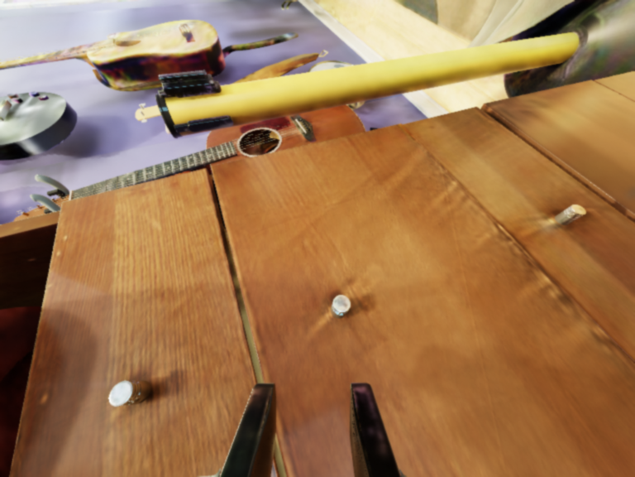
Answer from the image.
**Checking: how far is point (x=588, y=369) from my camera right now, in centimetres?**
Looks like 14.7 centimetres.

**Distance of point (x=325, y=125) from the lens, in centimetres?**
I'd estimate 66.3 centimetres.

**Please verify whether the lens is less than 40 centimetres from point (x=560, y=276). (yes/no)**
Yes.

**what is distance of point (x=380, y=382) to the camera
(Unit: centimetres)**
Approximately 14.0 centimetres.

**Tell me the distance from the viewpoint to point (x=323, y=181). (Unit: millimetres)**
Roughly 224 millimetres from the viewpoint.

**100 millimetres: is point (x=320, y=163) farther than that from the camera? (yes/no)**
Yes.

